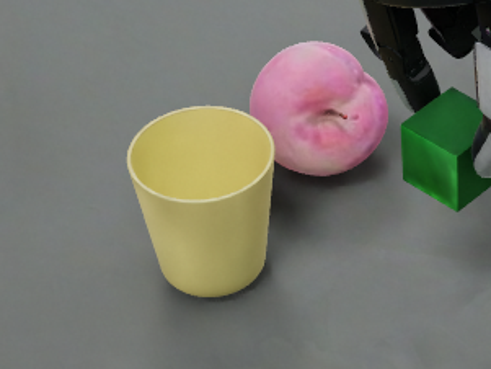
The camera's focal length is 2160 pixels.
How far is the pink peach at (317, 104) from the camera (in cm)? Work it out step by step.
Real size ≈ 7.7 cm
Edge pixels: (286, 49), (352, 167)
Size in pixels = √((352 - 286)² + (167 - 49)²) = 135 px
Distance from the camera = focal length · real size / size in pixels = 2160 · 7.7 / 135 = 123.2 cm
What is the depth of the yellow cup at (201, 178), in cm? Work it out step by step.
Real size ≈ 10.3 cm
Edge pixels: (201, 106), (201, 296)
Size in pixels = 296 - 106 = 190 px
Distance from the camera = focal length · real size / size in pixels = 2160 · 10.3 / 190 = 117.1 cm
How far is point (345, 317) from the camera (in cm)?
117.4
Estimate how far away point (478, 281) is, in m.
1.20
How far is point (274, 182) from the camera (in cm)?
125.5
